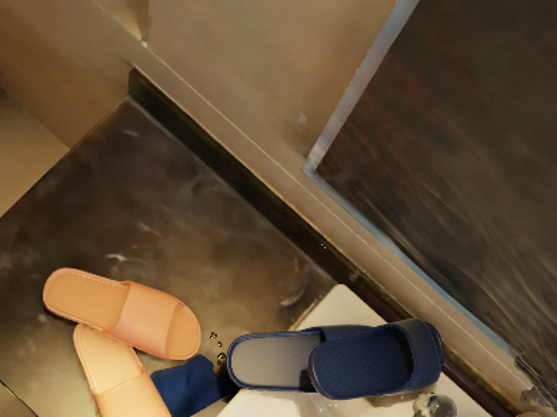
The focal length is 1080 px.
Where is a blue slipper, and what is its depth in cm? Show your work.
Location: (389, 372)
Edges: (369, 330), (384, 395)
Span in the image = √((384 - 369)² + (395 - 330)²) = 67 px
Real span ≈ 10.0 cm
Depth = focal length · real span / span in the image = 1080 · 10.0 / 67 = 161.2 cm
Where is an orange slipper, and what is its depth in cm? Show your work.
Location: (119, 312)
Edges: (48, 277), (201, 341)
Span in the image = √((201 - 48)² + (341 - 277)²) = 166 px
Real span ≈ 27.0 cm
Depth = focal length · real span / span in the image = 1080 · 27.0 / 166 = 175.7 cm
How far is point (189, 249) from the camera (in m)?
1.820
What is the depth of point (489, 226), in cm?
123.2
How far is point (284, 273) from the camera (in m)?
1.825
